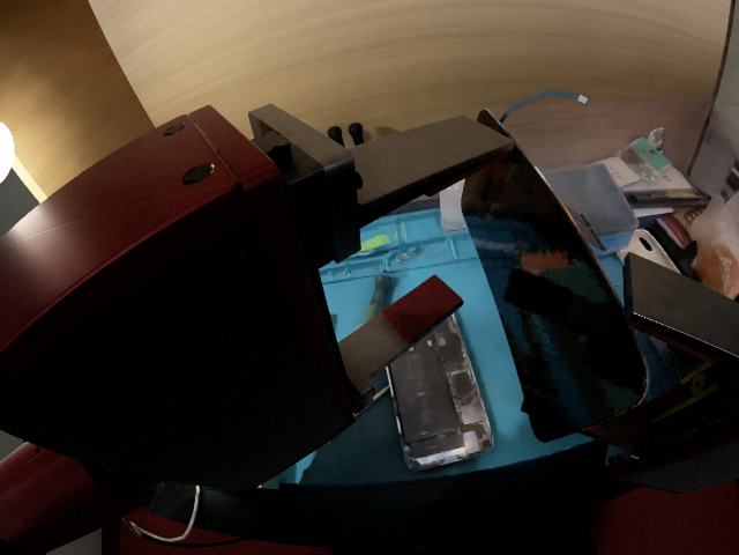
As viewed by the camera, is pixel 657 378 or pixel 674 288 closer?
pixel 674 288

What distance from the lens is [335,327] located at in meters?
0.345

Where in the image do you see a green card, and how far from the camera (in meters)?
(644, 156), 0.343 meters

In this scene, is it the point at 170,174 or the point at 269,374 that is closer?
the point at 170,174

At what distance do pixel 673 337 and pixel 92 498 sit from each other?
18.6cm

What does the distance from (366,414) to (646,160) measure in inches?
20.73

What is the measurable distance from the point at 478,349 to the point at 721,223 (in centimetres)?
41.8

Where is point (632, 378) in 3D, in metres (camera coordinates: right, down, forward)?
(0.072, 0.028, 0.065)

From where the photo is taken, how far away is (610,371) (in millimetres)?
75

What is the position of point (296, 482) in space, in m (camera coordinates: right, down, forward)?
(-0.068, 0.189, 0.251)

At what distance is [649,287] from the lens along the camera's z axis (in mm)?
68

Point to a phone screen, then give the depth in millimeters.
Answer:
(505, 202), 141 millimeters

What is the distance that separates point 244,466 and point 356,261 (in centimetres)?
29.3

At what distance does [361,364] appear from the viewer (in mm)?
158

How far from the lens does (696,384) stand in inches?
3.42

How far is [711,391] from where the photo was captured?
75mm

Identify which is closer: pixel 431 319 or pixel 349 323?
pixel 431 319

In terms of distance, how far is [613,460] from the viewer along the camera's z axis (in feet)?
0.396

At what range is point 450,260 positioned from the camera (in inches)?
14.32
